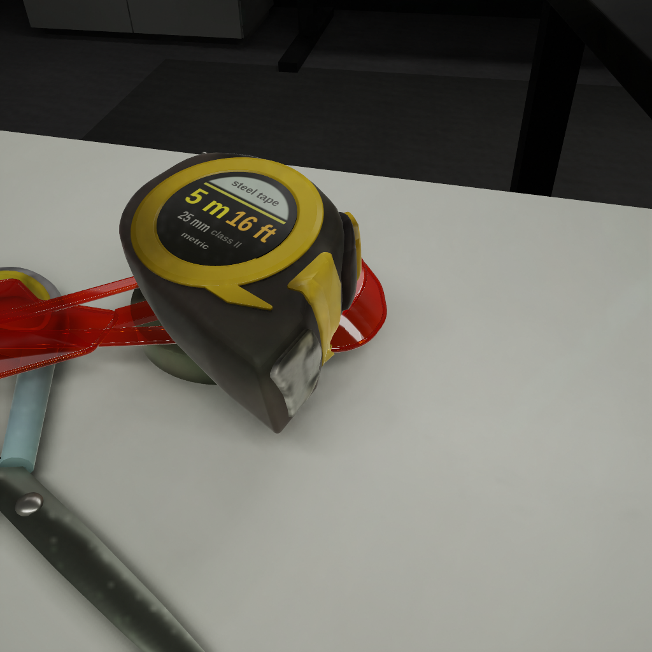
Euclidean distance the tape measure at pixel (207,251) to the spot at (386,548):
9.9 cm.
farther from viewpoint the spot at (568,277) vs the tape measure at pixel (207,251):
The spot at (568,277).
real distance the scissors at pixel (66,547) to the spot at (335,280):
10.6 cm.
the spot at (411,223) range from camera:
32.0 cm.
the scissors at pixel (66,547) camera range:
18.8 cm.
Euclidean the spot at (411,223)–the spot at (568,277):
7.5 cm.
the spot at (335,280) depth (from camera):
20.2 cm.
